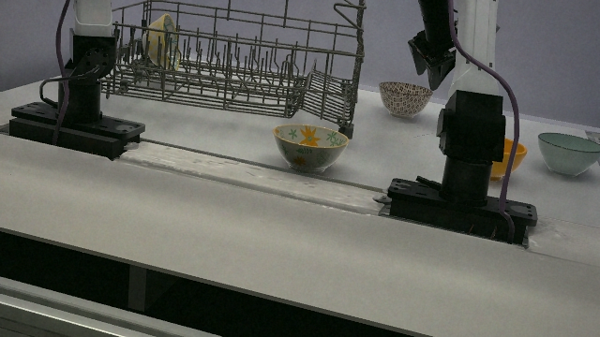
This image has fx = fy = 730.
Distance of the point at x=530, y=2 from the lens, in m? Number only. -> 1.66
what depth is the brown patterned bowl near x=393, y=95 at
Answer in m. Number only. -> 1.52
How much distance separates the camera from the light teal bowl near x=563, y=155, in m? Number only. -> 1.27
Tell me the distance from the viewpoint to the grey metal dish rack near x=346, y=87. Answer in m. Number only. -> 1.59
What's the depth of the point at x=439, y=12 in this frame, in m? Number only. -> 1.37
